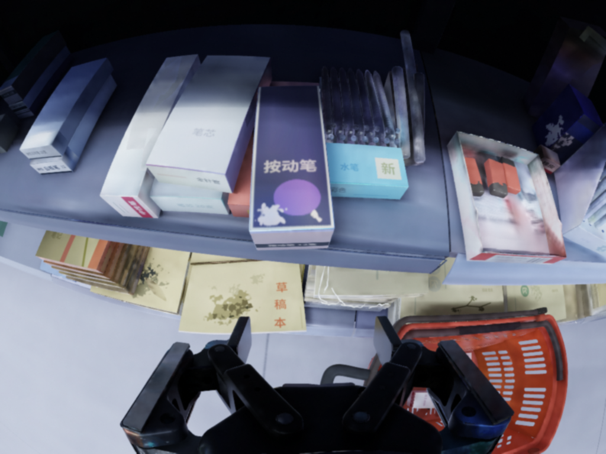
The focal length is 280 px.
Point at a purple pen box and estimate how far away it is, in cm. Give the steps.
Location: (297, 194)
Edges: (251, 167), (328, 167)
Size in the image = 328 − 251 = 77 px
Actual size ≈ 5.2 cm
Distance from the camera = focal length × actual size ÷ size in the image = 280 × 5.2 ÷ 77 = 18.9 cm
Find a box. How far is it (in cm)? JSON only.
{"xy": [210, 146], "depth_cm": 19.7}
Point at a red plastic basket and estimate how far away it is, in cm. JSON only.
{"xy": [554, 405], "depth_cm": 35.8}
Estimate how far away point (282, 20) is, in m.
0.358
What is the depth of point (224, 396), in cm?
11.0
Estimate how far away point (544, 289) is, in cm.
56.0
